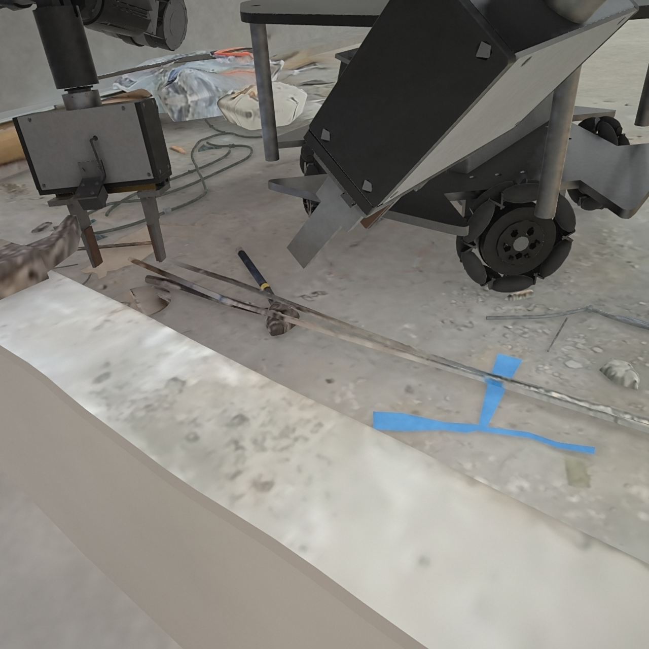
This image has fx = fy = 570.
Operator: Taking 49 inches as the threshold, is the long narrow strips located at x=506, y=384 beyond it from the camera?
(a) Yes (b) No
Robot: b
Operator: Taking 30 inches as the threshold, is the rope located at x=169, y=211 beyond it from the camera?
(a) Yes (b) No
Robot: a
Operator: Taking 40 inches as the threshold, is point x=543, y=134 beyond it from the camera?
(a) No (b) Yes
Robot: a
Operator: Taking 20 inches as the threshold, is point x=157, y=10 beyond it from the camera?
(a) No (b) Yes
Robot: b
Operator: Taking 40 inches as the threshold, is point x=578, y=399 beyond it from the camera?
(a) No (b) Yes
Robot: a
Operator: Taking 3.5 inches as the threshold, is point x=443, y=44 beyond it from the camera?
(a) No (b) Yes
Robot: b
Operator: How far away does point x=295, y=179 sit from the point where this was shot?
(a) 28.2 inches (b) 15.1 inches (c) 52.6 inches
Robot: a
